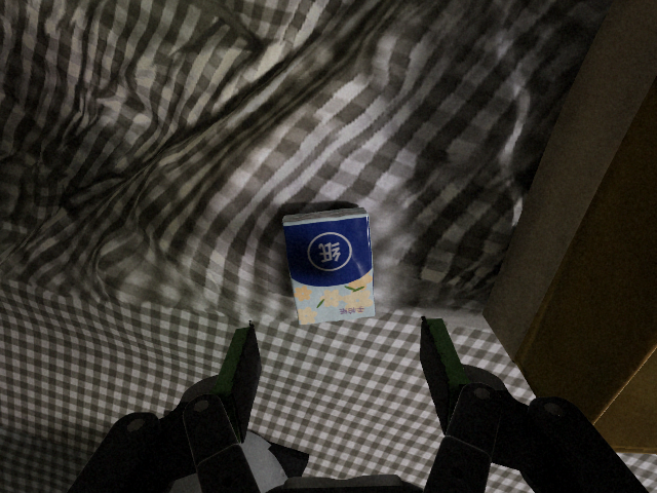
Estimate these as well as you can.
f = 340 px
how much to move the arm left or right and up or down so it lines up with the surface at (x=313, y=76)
Move 0.017 m to the left and 0.111 m up.
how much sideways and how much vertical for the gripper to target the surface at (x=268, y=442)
That's 0.077 m to the left and 0.274 m down.
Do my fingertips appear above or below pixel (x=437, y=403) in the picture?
The fingertips appear above pixel (x=437, y=403) in the picture.
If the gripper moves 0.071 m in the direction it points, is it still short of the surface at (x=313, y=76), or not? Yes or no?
Yes
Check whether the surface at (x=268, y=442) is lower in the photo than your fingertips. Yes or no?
Yes.
